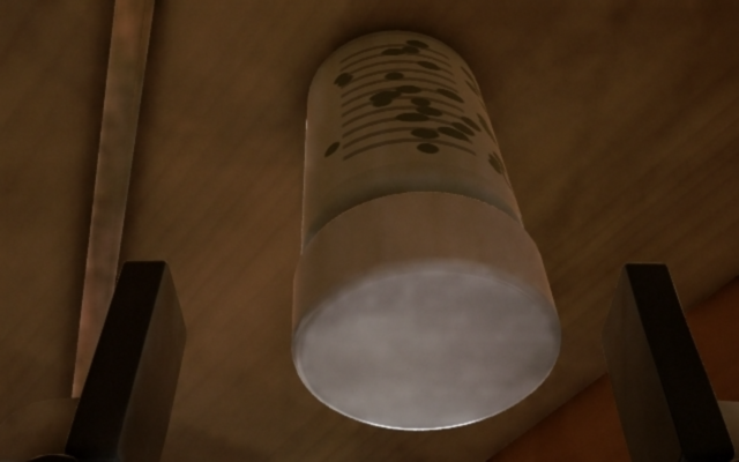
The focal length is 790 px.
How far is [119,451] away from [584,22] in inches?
4.97

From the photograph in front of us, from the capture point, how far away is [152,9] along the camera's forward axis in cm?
16.1

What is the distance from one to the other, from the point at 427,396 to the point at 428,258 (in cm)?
2.9

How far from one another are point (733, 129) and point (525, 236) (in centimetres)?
9.3

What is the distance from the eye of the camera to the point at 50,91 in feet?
0.586

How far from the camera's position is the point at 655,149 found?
0.625 ft

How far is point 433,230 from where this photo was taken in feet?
0.366

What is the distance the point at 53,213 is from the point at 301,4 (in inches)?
3.35

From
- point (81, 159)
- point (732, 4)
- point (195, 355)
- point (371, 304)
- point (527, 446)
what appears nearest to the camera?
point (371, 304)

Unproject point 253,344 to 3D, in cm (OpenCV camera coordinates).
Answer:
(-3.4, 3.3, 23.0)

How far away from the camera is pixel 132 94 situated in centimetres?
17.0

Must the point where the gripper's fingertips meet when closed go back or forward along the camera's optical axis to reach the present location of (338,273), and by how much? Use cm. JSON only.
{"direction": "back", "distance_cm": 3.7}

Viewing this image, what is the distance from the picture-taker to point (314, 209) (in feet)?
0.436

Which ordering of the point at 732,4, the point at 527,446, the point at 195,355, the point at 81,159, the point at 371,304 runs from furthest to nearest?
1. the point at 527,446
2. the point at 195,355
3. the point at 81,159
4. the point at 732,4
5. the point at 371,304

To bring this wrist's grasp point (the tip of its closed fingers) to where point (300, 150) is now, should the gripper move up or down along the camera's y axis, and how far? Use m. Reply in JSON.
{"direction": "up", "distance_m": 0.024}

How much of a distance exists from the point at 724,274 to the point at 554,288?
46 mm

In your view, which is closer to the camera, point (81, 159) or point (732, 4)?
point (732, 4)

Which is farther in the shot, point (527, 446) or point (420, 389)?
point (527, 446)

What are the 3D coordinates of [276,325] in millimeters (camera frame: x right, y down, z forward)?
(-26, 27, 225)

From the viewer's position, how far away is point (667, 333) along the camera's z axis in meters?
0.121

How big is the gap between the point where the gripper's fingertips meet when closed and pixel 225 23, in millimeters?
64

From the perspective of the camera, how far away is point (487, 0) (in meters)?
0.167

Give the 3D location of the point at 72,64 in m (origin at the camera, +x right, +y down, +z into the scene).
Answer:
(-0.066, -0.037, 0.175)

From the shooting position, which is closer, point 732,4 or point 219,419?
point 732,4

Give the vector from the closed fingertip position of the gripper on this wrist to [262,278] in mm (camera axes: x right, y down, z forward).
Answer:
(-33, 8, 66)

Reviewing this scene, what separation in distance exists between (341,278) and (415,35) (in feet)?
0.251

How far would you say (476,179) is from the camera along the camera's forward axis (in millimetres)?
128
